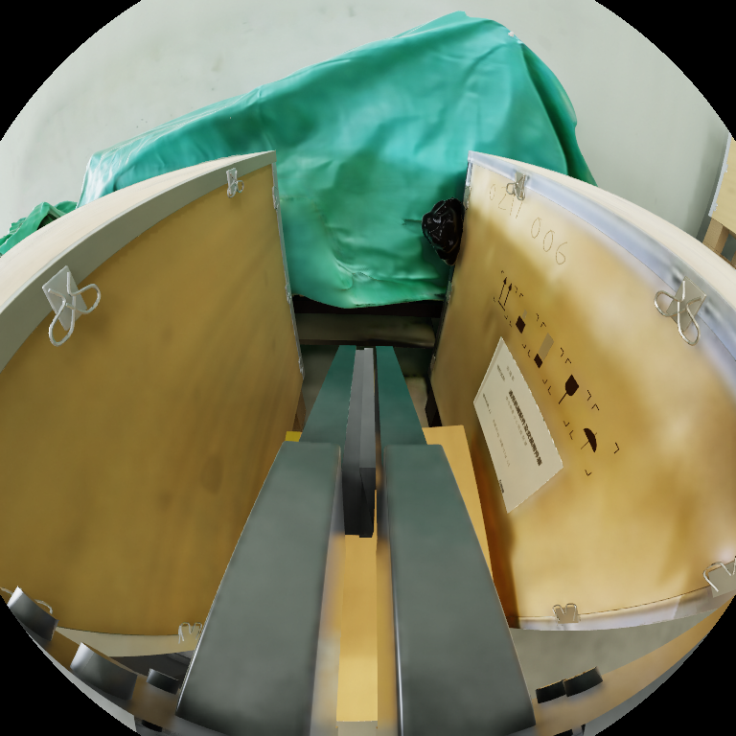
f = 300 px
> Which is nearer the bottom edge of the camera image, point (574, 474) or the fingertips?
point (574, 474)
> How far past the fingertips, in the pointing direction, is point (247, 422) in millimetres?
279
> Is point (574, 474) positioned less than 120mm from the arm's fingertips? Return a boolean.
false
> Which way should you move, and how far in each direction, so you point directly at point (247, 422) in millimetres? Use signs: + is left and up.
[+184, -219]
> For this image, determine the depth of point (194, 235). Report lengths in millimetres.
245
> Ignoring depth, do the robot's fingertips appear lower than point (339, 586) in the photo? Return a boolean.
false
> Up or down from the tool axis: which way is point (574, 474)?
down
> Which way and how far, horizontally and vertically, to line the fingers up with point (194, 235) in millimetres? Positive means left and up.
[+177, +52]
